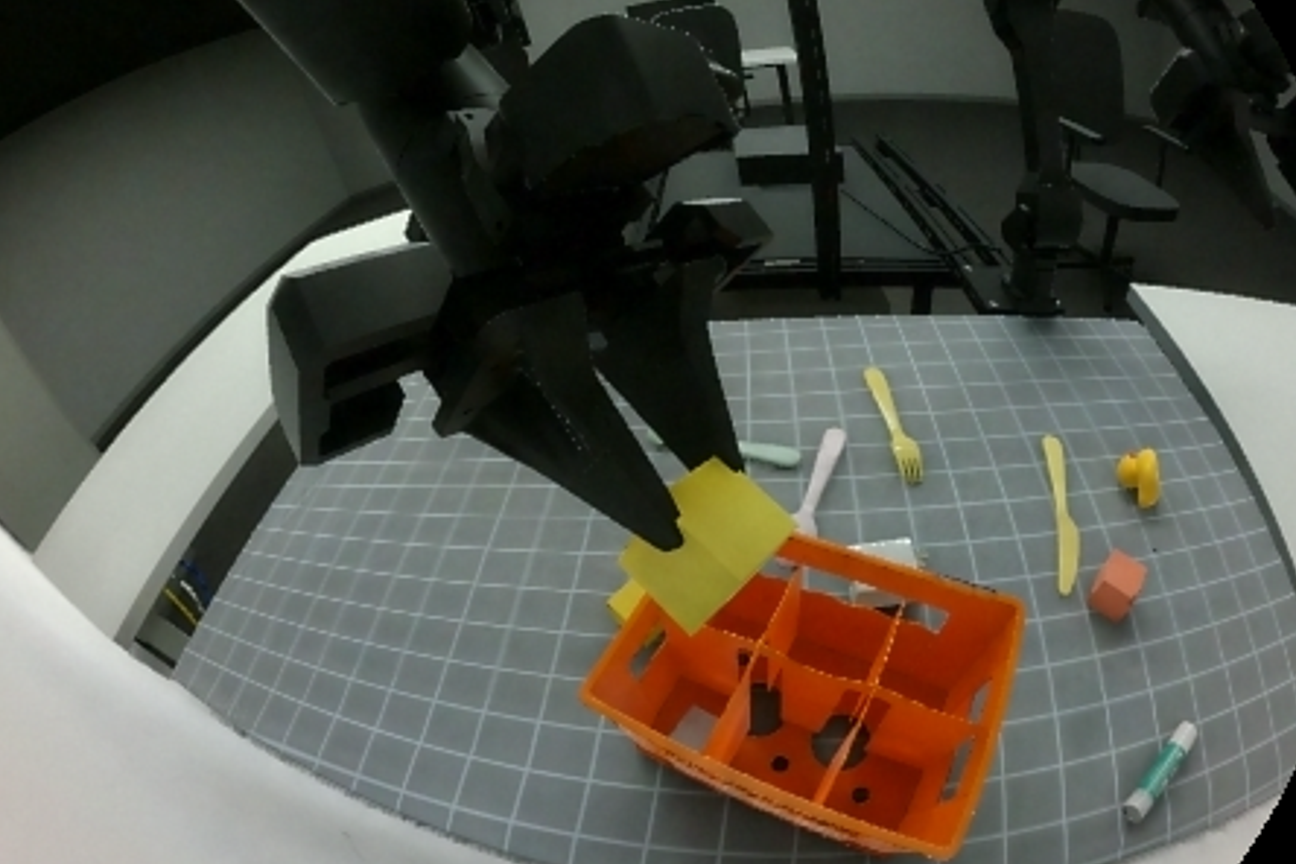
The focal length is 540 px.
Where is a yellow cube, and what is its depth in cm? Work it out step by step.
Location: (731, 506)
Edge pixels: (648, 595), (755, 487)
Size in pixels = sqrt((755 - 648)**2 + (595 - 487)**2) = 152 px
Real size ~ 4.7 cm
Depth = focal length * real size / size in pixels = 540 * 4.7 / 152 = 16.7 cm
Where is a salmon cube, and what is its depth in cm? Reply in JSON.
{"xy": [1122, 576], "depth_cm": 25.2}
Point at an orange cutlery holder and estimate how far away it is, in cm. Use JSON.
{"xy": [932, 699], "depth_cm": 28.2}
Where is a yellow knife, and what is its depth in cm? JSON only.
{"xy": [1069, 570], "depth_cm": 30.1}
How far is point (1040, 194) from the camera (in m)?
0.403
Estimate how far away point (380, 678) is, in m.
0.412
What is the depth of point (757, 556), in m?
0.142
